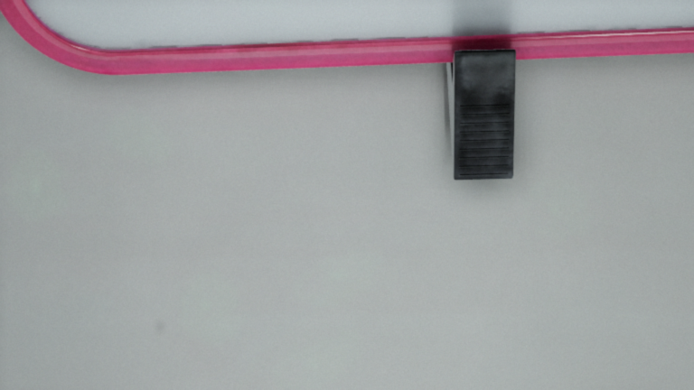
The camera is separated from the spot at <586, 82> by 60.4 cm.
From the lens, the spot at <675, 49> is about 57.6 cm away.
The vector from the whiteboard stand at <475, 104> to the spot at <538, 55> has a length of 1.9 cm.
